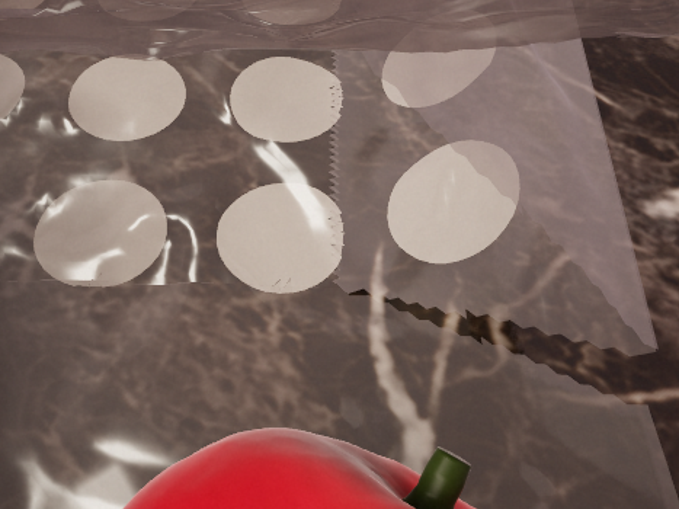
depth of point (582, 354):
15.4 centimetres
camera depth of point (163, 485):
7.7 centimetres
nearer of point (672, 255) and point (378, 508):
Point (378, 508)
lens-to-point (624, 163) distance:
19.1 centimetres
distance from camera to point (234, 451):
7.7 centimetres
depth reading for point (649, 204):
18.2 centimetres
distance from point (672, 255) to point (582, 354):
3.9 centimetres
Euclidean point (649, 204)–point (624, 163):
1.5 centimetres
